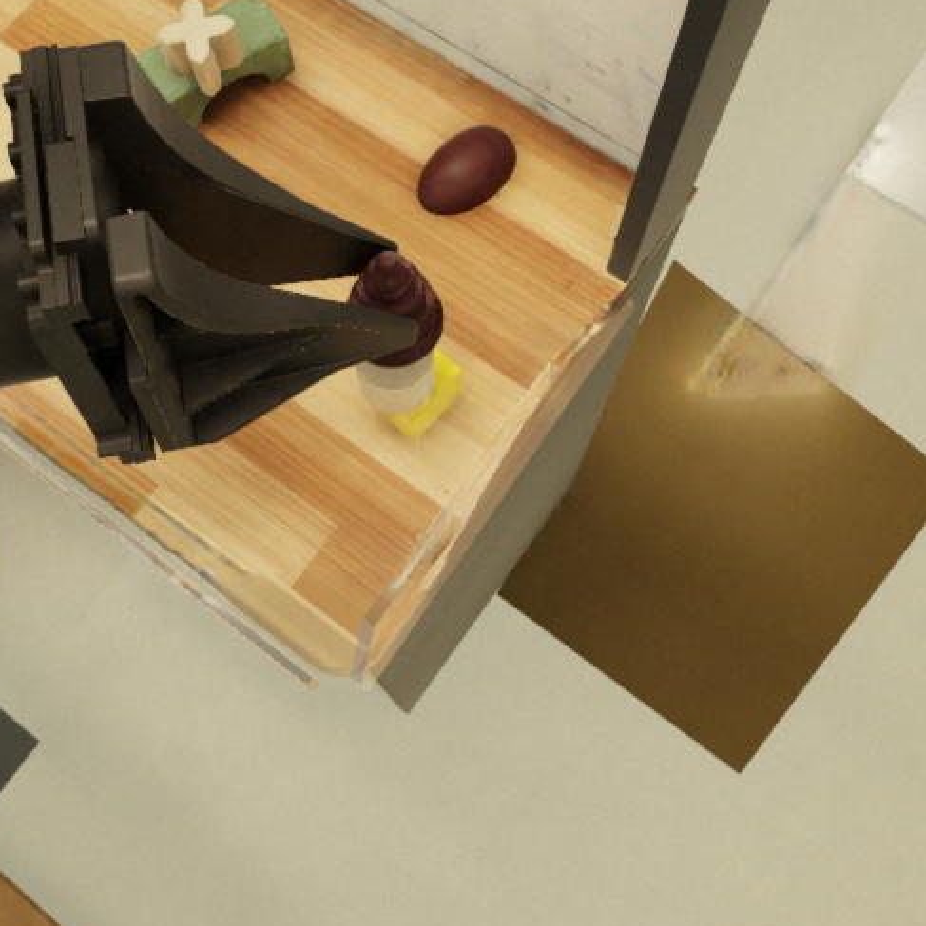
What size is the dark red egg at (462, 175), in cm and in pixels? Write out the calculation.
Actual span ≈ 4.7 cm
Endpoints: (427, 211), (505, 133)
Apparent span = sqrt((505 - 427)^2 + (211 - 133)^2) = 110 px
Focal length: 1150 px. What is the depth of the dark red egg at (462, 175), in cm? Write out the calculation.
Depth = focal length * actual span / apparent span = 1150 * 4.7 / 110 = 49.1 cm
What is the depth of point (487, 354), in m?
0.475
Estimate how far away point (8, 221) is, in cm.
30.1
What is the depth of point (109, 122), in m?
0.298
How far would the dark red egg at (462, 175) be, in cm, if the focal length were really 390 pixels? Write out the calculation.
Depth = focal length * actual span / apparent span = 390 * 4.7 / 110 = 16.7 cm
